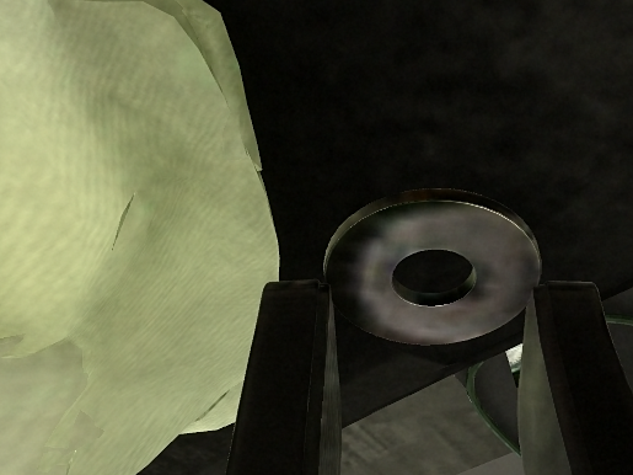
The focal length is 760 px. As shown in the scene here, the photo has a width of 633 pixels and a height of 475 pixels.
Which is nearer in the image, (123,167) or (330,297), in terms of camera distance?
(330,297)

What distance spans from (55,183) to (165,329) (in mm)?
45

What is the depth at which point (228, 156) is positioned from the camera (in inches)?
6.38

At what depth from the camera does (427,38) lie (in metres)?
0.173

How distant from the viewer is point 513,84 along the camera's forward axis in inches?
7.02

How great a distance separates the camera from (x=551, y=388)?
0.065 m

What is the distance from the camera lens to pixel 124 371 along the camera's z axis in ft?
0.582

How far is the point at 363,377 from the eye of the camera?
0.828 ft

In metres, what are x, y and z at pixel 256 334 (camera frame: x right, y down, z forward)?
(-0.005, 0.009, 0.071)

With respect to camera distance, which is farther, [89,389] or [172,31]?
[89,389]

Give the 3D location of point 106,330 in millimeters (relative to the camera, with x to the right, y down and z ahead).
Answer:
(-43, 19, 164)

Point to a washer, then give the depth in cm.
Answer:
(354, 276), 7.7 cm

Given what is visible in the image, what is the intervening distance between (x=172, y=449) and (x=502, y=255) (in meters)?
0.230

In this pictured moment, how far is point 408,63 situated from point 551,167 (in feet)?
0.158

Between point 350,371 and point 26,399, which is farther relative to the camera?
point 350,371

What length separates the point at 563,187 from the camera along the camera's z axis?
0.644ft

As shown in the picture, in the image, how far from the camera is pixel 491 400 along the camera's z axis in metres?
0.393

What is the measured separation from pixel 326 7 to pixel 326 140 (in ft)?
0.115
